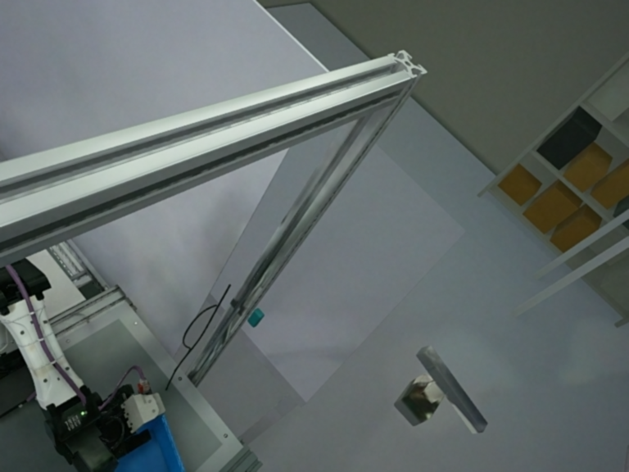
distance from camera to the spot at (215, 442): 1.177 m
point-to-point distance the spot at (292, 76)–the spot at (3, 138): 1.128 m
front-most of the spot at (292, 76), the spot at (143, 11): The spot at (292, 76)
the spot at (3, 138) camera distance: 1.369 m
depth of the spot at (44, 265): 1.251 m
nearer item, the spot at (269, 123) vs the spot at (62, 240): The spot at (62, 240)
